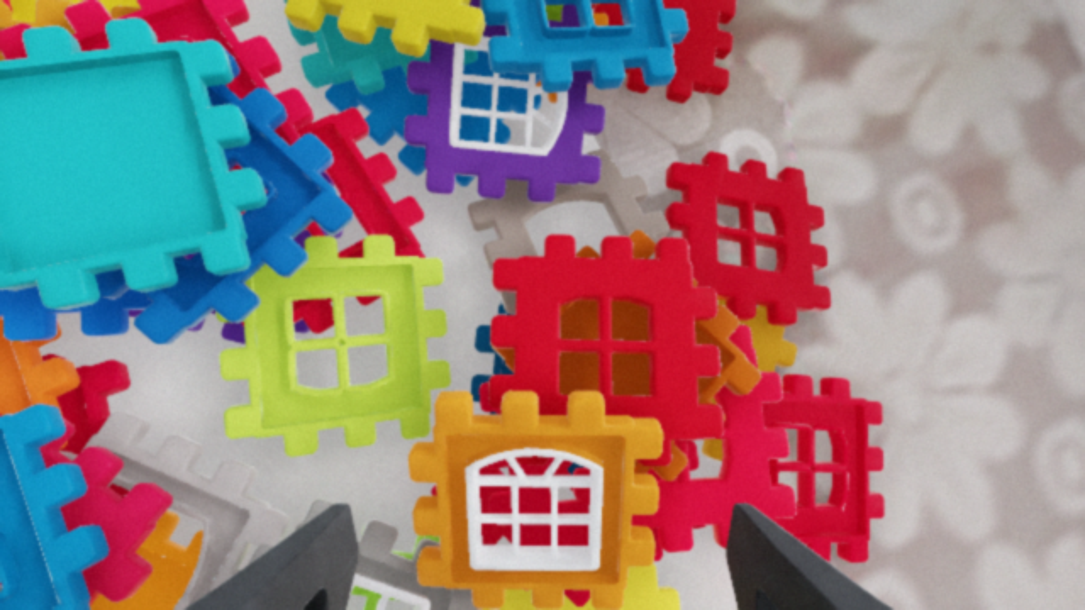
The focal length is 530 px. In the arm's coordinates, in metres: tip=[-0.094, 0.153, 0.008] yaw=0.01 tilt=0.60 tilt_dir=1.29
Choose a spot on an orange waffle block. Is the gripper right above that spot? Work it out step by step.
Orange waffle block: at (609, 505)
Where the gripper would land: (520, 498)
Offset right in the image ≈ 0.019 m
Offset up in the image ≈ 0.001 m
Image right, in the arm's axes = (cos(yaw), sin(yaw)) = (cos(0.01), sin(0.01)) = (1.000, 0.010)
Image up, in the arm's axes = (-sin(yaw), cos(yaw)) = (-0.010, 1.000)
Move = offset right * image right + offset up * image up = 0.019 * (1.000, 0.010) + 0.001 * (-0.010, 1.000) = (0.019, 0.001) m
Target = tip + move = (-0.094, 0.153) + (0.019, 0.001) = (-0.075, 0.154) m
Distance to move = sqrt(0.019^2 + 0.001^2) = 0.019 m
Lined up (within 0.02 m)? 0.019 < 0.02, so yes
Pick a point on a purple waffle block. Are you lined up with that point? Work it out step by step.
Purple waffle block: at (448, 60)
Where the gripper would land: (520, 498)
Offset right in the image ≈ -0.021 m
Offset up in the image ≈ 0.116 m
Image right, in the arm's axes = (cos(yaw), sin(yaw)) = (cos(0.01), sin(0.01)) = (1.000, 0.010)
Image up, in the arm's axes = (-sin(yaw), cos(yaw)) = (-0.010, 1.000)
Move = offset right * image right + offset up * image up = -0.021 * (1.000, 0.010) + 0.116 * (-0.010, 1.000) = (-0.022, 0.116) m
Target = tip + move = (-0.094, 0.153) + (-0.022, 0.116) = (-0.116, 0.269) m
Distance to move = sqrt((-0.022)^2 + 0.116^2) = 0.118 m
Lined up (within 0.02 m)? 0.118 >= 0.02, so no
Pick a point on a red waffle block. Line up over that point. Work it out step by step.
Red waffle block: at (704, 183)
Where the gripper would land: (520, 498)
Offset right in the image ≈ 0.061 m
Offset up in the image ≈ 0.092 m
Image right, in the arm's axes = (cos(yaw), sin(yaw)) = (cos(0.01), sin(0.01)) = (1.000, 0.010)
Image up, in the arm's axes = (-sin(yaw), cos(yaw)) = (-0.010, 1.000)
Move = offset right * image right + offset up * image up = 0.061 * (1.000, 0.010) + 0.092 * (-0.010, 1.000) = (0.060, 0.093) m
Target = tip + move = (-0.094, 0.153) + (0.060, 0.093) = (-0.034, 0.246) m
Distance to move = sqrt(0.060^2 + 0.093^2) = 0.111 m
Lined up before the move (within 0.02 m)? 0.111 >= 0.02, so no
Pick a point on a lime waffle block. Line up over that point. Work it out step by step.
Lime waffle block: at (289, 410)
Where the gripper would land: (520, 498)
Offset right in the image ≈ -0.059 m
Offset up in the image ≈ 0.023 m
Image right, in the arm's axes = (cos(yaw), sin(yaw)) = (cos(0.01), sin(0.01)) = (1.000, 0.010)
Image up, in the arm's axes = (-sin(yaw), cos(yaw)) = (-0.010, 1.000)
Move = offset right * image right + offset up * image up = -0.059 * (1.000, 0.010) + 0.023 * (-0.010, 1.000) = (-0.059, 0.022) m
Target = tip + move = (-0.094, 0.153) + (-0.059, 0.022) = (-0.153, 0.175) m
Distance to move = sqrt((-0.059)^2 + 0.022^2) = 0.063 m
Lined up before the move (within 0.02 m)? 0.063 >= 0.02, so no
